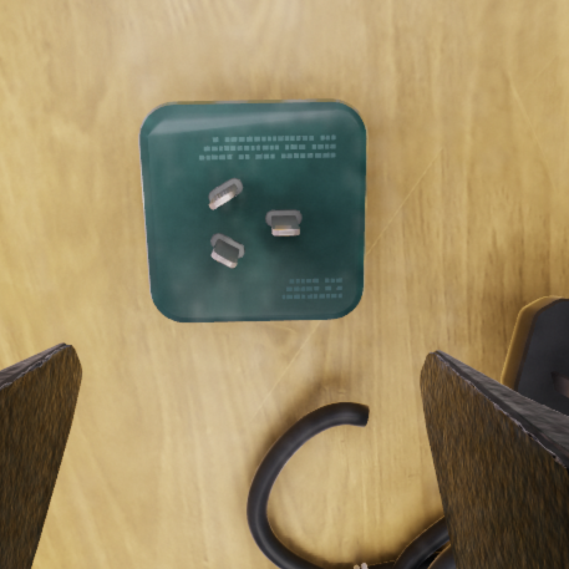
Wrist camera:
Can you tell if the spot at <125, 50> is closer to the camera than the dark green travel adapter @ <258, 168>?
no
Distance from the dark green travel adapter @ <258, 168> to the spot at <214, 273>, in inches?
about 1.1 in
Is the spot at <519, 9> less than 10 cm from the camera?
no
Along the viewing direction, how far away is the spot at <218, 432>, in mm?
about 234 mm
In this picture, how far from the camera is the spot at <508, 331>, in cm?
about 22.7 cm
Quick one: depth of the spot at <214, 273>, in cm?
about 15.9 cm
